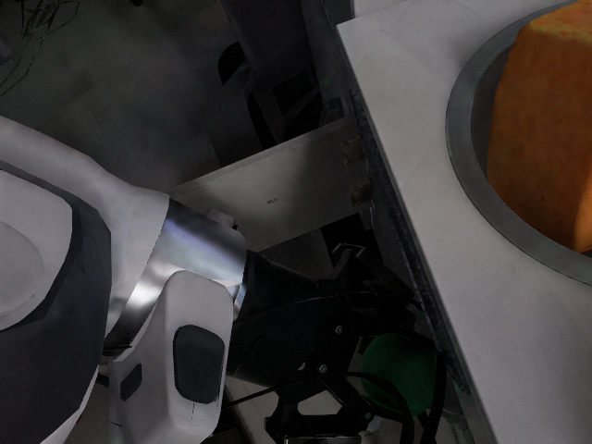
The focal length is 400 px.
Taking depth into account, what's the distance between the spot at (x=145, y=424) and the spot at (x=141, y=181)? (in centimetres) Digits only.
129
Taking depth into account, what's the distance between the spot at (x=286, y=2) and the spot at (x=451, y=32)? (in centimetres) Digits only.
39
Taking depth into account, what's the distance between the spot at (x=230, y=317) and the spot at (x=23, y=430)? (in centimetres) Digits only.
10
